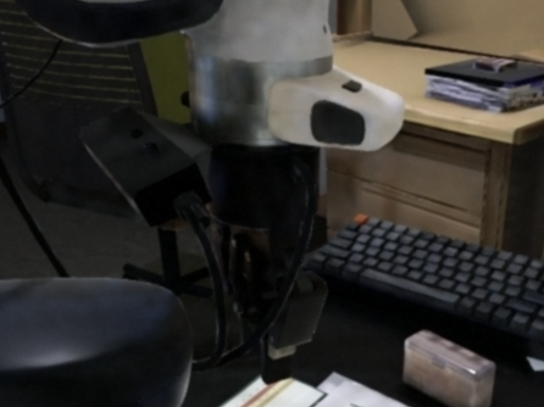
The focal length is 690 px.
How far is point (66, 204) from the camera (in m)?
1.858
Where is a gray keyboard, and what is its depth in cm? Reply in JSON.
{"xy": [465, 302], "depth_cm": 69.5}
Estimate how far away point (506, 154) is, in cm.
145.6
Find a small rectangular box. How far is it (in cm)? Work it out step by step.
Position in the image: (442, 375)
Endpoints: (404, 352), (491, 395)
Size in pixels = sqrt((491 - 404)^2 + (395 - 352)^2) = 97 px
Actual size ≈ 8.4 cm
Distance from the camera = focal length * actual size / size in pixels = 690 * 8.4 / 97 = 59.8 cm
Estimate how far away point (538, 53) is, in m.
2.042
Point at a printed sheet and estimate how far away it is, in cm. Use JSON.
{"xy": [331, 385], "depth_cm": 61.1}
